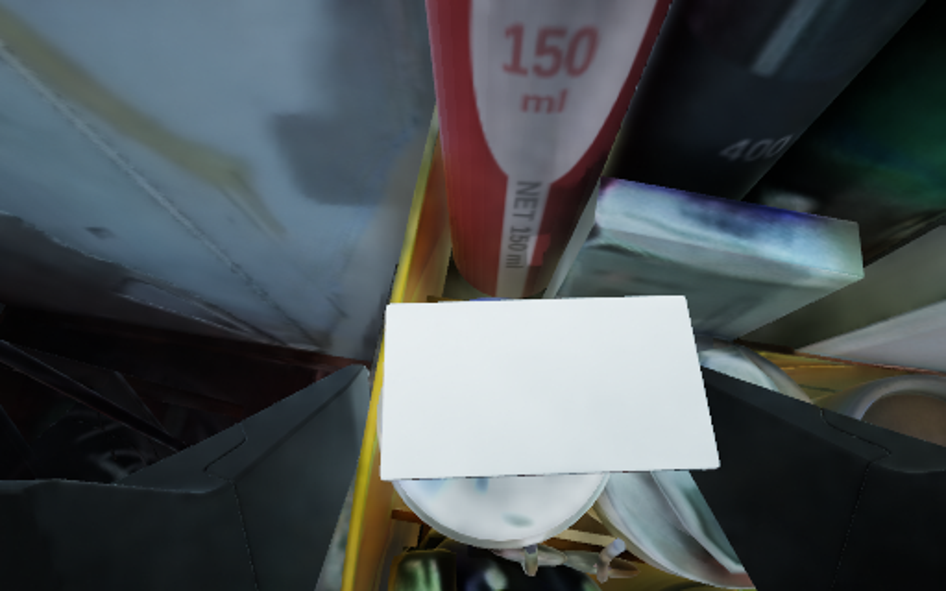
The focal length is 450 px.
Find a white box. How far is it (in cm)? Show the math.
Position in the image: (531, 353)
Endpoints: (382, 392), (701, 381)
Apparent size = sqrt((701 - 382)^2 + (392 - 381)^2) = 319 px
Real size: about 4.3 cm
Depth = focal length * real size / apparent size = 450 * 4.3 / 319 = 6.1 cm
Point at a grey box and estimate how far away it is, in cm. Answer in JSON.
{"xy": [745, 246], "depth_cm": 12.9}
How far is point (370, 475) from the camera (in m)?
0.158
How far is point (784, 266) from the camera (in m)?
0.129
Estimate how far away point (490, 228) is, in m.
0.180
